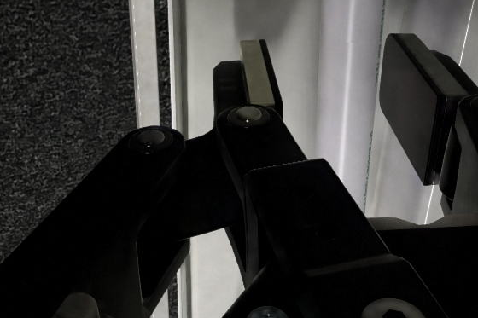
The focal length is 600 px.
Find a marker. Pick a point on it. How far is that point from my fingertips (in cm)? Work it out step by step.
Where the fingertips would meet: at (321, 71), depth ≈ 15.9 cm
Marker: at (356, 32), depth ≈ 16.1 cm
Ahead = object depth − fingertip depth = 16.1 − 15.9 = 0.2 cm
Right of the fingertips ≈ 1.0 cm
Down from the fingertips ≈ -1.1 cm
Distance = √(ahead² + right² + down²) = √(0.2² + 1.0² + (-1.1)²) = 1.5 cm
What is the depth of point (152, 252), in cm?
11.1
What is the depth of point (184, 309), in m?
0.202
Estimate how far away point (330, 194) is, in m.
0.083
